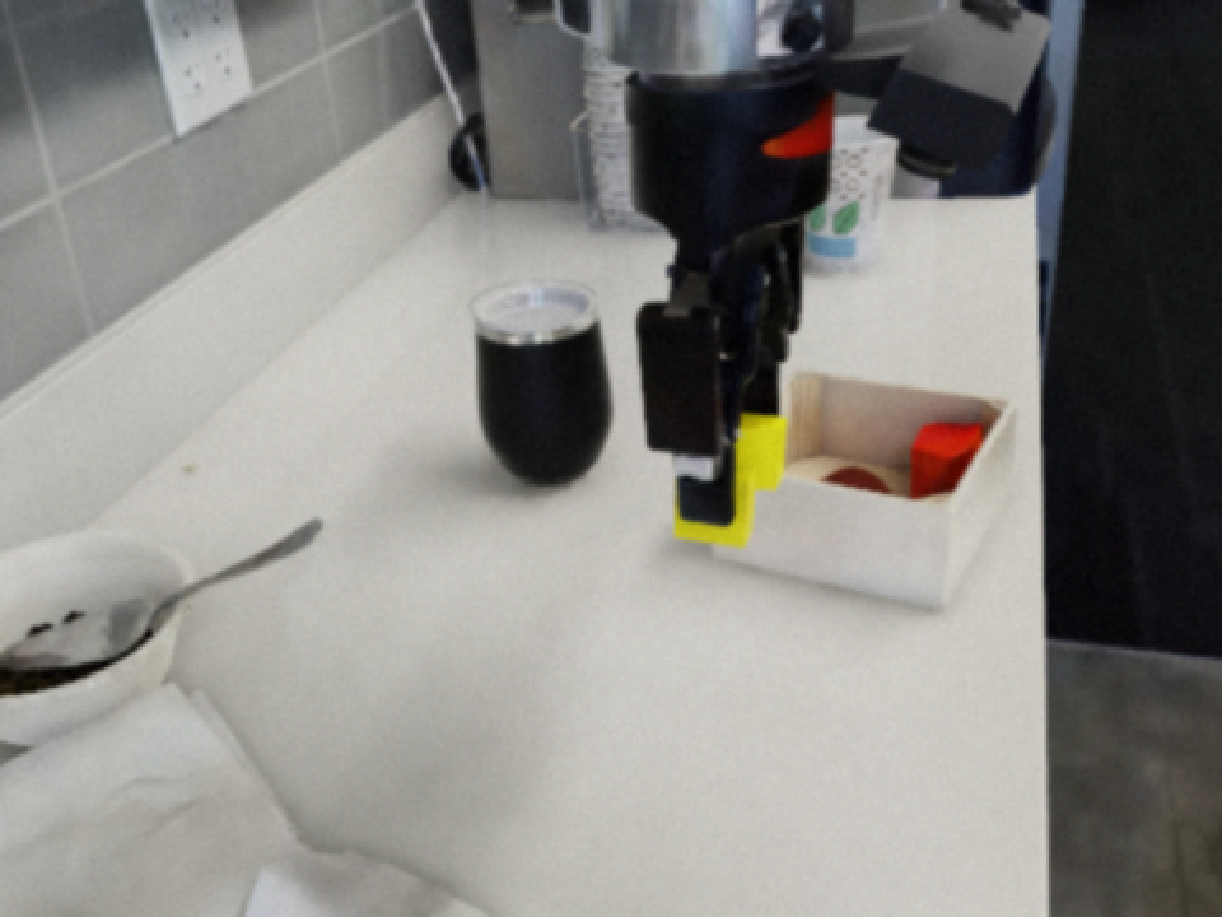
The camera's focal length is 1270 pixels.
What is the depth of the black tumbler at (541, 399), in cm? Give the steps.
Physical size: about 8.4 cm
Opposite edges: (478, 409), (610, 389)
Size in the image = sqrt((610 - 478)^2 + (409 - 389)^2) = 134 px
Distance from the camera = focal length * physical size / size in the image = 1270 * 8.4 / 134 = 79.6 cm
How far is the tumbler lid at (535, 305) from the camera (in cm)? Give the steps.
Physical size: about 8.2 cm
Opposite edges: (469, 305), (595, 305)
Size in the image = 595 - 469 = 126 px
Distance from the camera = focal length * physical size / size in the image = 1270 * 8.2 / 126 = 82.7 cm
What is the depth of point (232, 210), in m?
1.036
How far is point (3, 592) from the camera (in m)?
0.724
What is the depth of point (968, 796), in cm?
55.4
